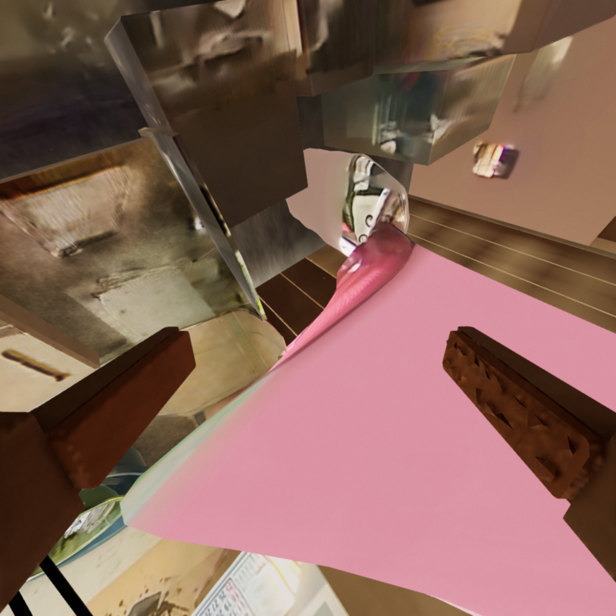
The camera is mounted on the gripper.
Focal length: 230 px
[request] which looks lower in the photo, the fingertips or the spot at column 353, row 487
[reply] the spot at column 353, row 487
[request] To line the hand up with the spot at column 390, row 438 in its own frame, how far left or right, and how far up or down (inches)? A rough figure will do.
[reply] 5 inches right, 11 inches down
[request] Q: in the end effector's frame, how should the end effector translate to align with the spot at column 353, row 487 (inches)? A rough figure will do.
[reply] 2 inches right, 12 inches down
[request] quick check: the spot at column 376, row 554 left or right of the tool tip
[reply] right
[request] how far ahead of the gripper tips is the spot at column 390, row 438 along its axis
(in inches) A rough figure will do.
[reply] approx. 8 inches
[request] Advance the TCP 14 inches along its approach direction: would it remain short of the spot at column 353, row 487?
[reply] no
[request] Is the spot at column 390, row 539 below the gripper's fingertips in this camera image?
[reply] yes
